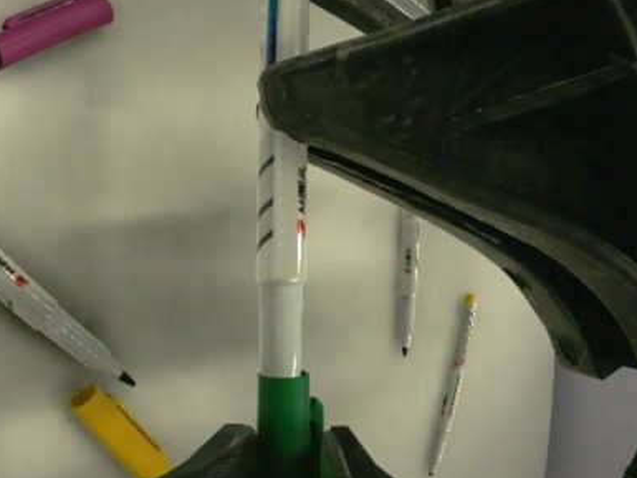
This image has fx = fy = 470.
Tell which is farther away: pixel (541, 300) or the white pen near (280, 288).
Pixel (541, 300).

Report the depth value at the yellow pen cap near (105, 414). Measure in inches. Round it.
5 inches.

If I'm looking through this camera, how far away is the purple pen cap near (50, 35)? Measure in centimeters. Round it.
11 centimeters.

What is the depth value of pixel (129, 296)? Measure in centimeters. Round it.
14 centimeters.

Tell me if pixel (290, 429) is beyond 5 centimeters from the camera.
Yes.

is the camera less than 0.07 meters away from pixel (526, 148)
No.

